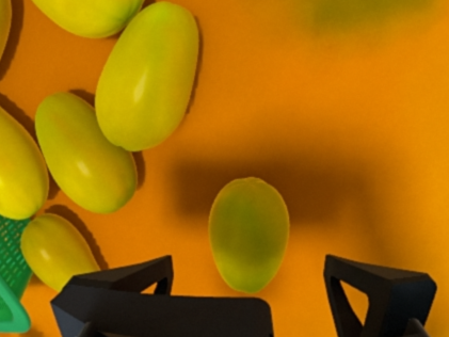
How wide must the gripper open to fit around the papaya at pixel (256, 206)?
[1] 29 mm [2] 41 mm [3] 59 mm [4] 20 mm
[3] 59 mm
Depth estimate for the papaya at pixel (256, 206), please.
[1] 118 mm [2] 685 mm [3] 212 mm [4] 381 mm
[3] 212 mm
